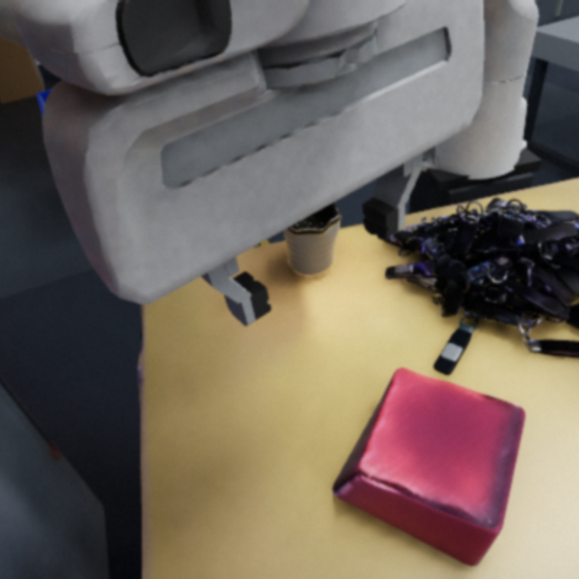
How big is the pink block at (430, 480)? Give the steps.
Physical span ≈ 13.1 cm
Edge pixels: (404, 532), (477, 392)
Span in the image = √((477 − 404)² + (532 − 392)²) = 158 px
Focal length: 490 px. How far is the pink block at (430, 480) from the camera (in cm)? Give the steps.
Depth = focal length × physical span ÷ span in the image = 490 × 13.1 ÷ 158 = 40.6 cm
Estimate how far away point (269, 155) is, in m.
0.18
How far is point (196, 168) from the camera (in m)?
0.17
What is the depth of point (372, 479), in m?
0.38
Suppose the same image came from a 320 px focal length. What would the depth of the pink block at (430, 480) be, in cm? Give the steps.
Depth = focal length × physical span ÷ span in the image = 320 × 13.1 ÷ 158 = 26.5 cm
